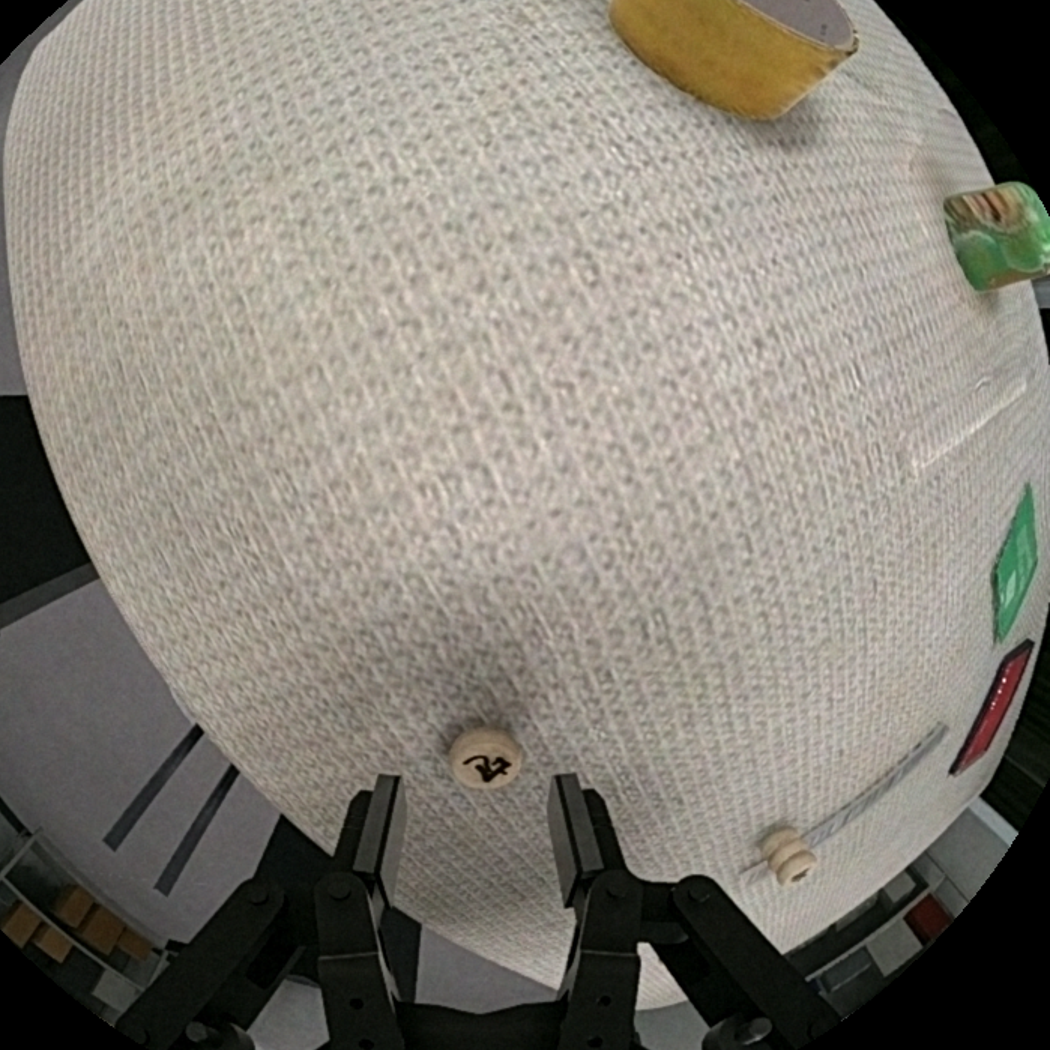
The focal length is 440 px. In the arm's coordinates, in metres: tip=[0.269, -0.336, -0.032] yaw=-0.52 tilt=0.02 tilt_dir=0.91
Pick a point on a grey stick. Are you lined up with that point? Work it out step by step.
Grey stick: pixel (861, 804)
Going straight down, the gripper lands at: (476, 757)
Gap right in the image ≈ 0.249 m
Gap up in the image ≈ -0.115 m
Image right, in the arm's axes = (cos(yaw), sin(yaw)) = (cos(-0.52), sin(-0.52)) = (0.868, -0.497)
Image up, in the arm's axes = (-sin(yaw), cos(yaw)) = (0.497, 0.868)
Move = gap right × image right + gap up × image up = 0.249 × (0.868, -0.497) + (-0.115) × (0.497, 0.868) = (0.159, -0.224) m
Goal = tip + move = (0.269, -0.336) + (0.159, -0.224) = (0.428, -0.560) m
Length of the move = √(0.159² + (-0.224)²) = 0.275 m
Lined up (within 0.02 m)? 0.275 ≥ 0.02, so no
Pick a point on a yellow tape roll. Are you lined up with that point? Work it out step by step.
Yellow tape roll: pixel (747, 78)
Going straight down, the gripper lands at: (476, 757)
Gap right in the image ≈ 0.092 m
Gap up in the image ≈ 0.232 m
Image right, in the arm's axes = (cos(yaw), sin(yaw)) = (cos(-0.52), sin(-0.52)) = (0.868, -0.497)
Image up, in the arm's axes = (-sin(yaw), cos(yaw)) = (0.497, 0.868)
Move = gap right × image right + gap up × image up = 0.092 × (0.868, -0.497) + 0.232 × (0.497, 0.868) = (0.195, 0.156) m
Goal = tip + move = (0.269, -0.336) + (0.195, 0.156) = (0.464, -0.180) m
Length of the move = √(0.195² + 0.156²) = 0.250 m
Lined up (within 0.02 m)? 0.250 ≥ 0.02, so no
